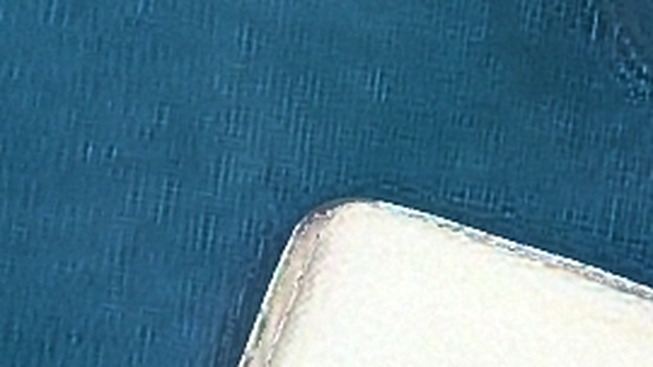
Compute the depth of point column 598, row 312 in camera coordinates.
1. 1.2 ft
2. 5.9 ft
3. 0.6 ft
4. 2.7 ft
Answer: 2.
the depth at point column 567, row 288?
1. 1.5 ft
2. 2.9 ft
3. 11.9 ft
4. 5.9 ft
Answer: 4.
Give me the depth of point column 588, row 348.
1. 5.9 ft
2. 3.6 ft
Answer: 1.
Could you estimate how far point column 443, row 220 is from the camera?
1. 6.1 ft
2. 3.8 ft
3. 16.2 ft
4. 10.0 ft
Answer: 1.
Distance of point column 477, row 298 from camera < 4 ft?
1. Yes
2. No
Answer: 2.
